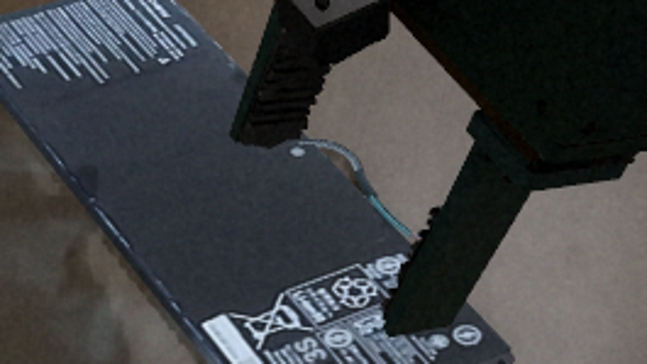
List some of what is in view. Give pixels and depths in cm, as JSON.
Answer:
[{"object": "black battery", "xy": [260, 233], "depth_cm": 67.4}]

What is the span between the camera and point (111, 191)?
2.257ft

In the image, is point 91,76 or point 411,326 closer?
point 411,326

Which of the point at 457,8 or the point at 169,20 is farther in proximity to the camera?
the point at 169,20

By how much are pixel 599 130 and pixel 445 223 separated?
0.204 ft

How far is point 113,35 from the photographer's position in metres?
0.764

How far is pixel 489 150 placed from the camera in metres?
0.509

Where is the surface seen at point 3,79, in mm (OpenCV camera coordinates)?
(-123, -40, 737)

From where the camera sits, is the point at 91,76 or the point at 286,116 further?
the point at 91,76

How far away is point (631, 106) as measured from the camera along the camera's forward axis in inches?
19.35

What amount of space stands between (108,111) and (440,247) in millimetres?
223

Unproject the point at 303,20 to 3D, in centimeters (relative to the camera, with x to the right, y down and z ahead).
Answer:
(-0.5, -4.3, 51.2)

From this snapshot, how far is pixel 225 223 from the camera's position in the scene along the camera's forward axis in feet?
2.223

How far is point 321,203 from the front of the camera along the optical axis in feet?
2.260

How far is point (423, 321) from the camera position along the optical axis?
0.564 meters

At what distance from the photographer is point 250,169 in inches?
27.63

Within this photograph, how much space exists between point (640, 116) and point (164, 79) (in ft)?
0.934

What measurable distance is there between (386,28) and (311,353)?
0.480 feet
